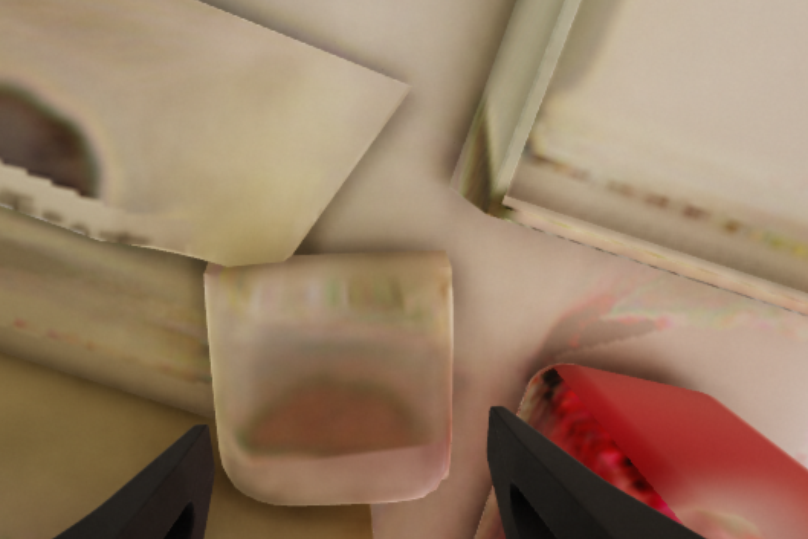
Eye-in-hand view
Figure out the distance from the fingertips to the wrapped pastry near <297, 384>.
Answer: 2.8 cm.
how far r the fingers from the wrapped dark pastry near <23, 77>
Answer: 11.4 cm.
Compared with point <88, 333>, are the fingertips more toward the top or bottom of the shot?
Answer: Bottom.
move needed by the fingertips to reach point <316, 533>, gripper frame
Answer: Left: 0.9 cm / down: 5.2 cm / forward: 1.8 cm.
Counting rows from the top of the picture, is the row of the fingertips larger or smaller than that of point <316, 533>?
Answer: Smaller.
